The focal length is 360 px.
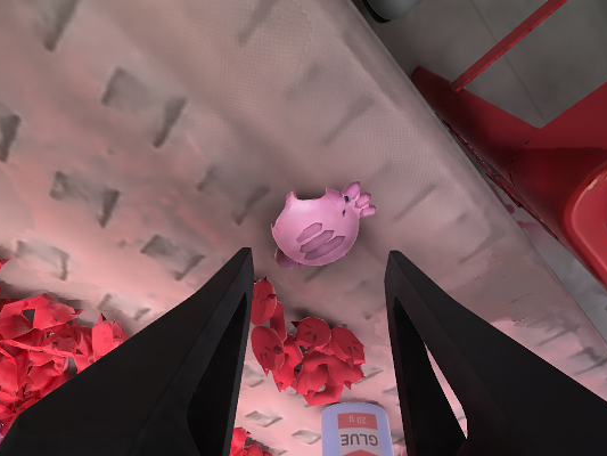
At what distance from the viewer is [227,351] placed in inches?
4.09

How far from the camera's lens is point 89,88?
0.313ft

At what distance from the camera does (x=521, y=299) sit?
0.486ft

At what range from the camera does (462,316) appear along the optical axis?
0.255 feet

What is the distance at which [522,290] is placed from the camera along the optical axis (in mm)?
145

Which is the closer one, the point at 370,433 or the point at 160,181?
the point at 160,181

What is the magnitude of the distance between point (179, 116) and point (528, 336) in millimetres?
167

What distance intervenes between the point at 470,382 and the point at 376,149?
0.07 meters

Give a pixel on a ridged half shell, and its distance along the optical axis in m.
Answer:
[336,222], 0.109 m

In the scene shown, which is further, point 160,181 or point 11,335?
point 11,335

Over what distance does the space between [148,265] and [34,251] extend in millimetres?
42

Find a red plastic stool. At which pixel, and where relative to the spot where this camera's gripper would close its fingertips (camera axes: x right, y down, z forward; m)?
(593, 139), offset (0.311, -0.108, 0.285)

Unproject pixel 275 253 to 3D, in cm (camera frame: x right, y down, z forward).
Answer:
(-1.0, 0.9, 13.0)

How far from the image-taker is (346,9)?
0.09 metres

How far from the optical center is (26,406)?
169 mm

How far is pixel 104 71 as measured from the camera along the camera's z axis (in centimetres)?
9.3

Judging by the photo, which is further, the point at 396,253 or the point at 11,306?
the point at 11,306

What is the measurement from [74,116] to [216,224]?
2.01 inches

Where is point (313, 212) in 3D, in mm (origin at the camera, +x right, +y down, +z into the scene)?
(3, -5, 108)
